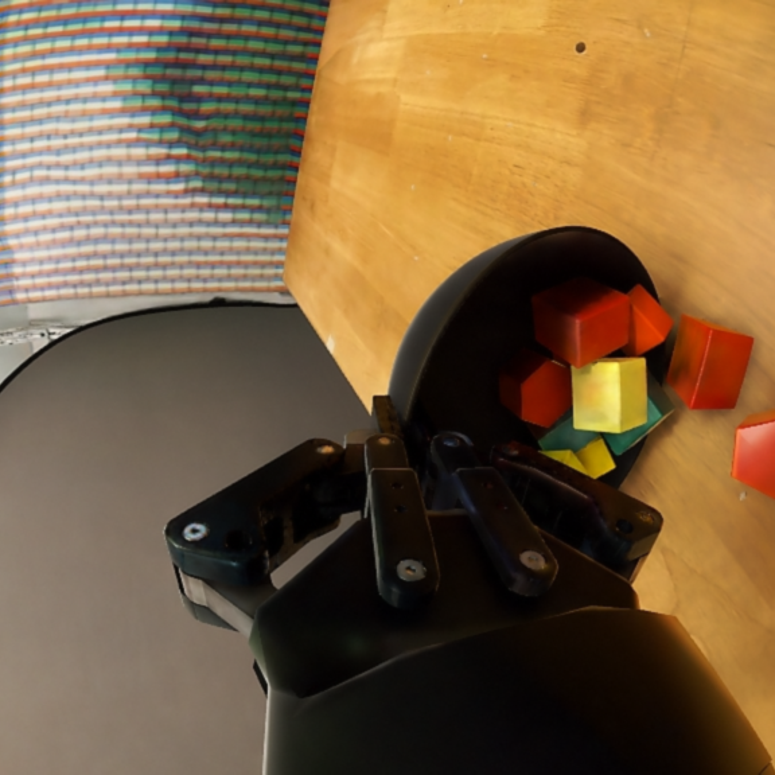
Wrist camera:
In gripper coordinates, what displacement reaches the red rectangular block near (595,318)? Right: 93 millimeters, up: 45 millimeters, forward: 5 millimeters.
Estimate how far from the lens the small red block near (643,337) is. Approx. 169 millimeters.
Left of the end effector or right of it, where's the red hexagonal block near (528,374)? Right.
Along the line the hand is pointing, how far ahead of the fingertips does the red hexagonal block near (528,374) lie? Approx. 34 millimeters.
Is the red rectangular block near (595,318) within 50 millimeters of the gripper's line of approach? No.
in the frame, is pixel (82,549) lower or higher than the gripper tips Lower.
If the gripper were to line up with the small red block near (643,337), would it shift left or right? Right.
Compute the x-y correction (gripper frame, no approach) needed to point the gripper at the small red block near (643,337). Right: 131 millimeters, up: 37 millimeters.
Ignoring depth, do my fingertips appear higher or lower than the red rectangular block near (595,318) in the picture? Lower.
